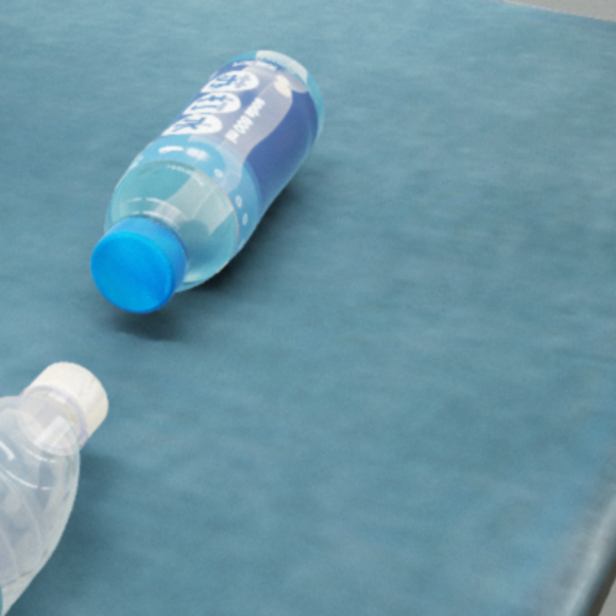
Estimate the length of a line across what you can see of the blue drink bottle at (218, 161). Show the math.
True size ≈ 6.4 cm
Edge pixels: (170, 123), (271, 203)
Size in pixels = √((271 - 170)² + (203 - 123)²) = 129 px
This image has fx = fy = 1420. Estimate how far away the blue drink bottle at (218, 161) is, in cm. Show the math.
Depth = focal length · true size / size in pixels = 1420 · 6.4 / 129 = 70.4 cm
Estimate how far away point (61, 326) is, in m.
0.67
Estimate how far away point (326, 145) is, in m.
0.84
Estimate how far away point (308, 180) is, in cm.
79.8
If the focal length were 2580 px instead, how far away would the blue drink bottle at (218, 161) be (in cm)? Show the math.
Depth = focal length · true size / size in pixels = 2580 · 6.4 / 129 = 128.0 cm
